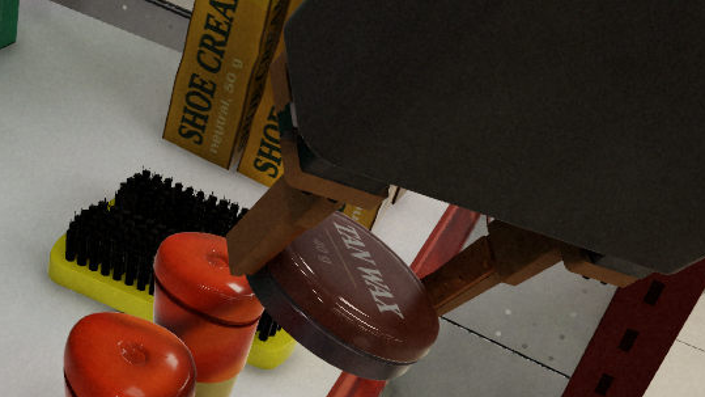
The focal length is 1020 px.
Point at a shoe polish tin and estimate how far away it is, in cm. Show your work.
Location: (311, 333)
Edge pixels: (249, 285), (398, 376)
Apparent span = √((398 - 249)² + (376 - 285)²) = 175 px
Physical span ≈ 5.3 cm
Distance = focal length · physical span / apparent span = 1020 · 5.3 / 175 = 30.9 cm
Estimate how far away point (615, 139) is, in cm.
23.0
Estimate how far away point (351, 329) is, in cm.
28.8
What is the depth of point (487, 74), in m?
0.205
